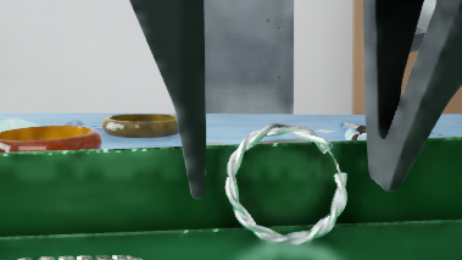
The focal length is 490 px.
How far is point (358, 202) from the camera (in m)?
0.182
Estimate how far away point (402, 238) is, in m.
0.169
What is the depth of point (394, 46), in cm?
15.7
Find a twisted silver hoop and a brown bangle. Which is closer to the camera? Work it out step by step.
Twisted silver hoop: at (324, 228), depth ≈ 16.7 cm
Brown bangle: at (165, 127), depth ≈ 40.9 cm
Compare the depths: 16.7 < 40.9
Closer to the camera: twisted silver hoop
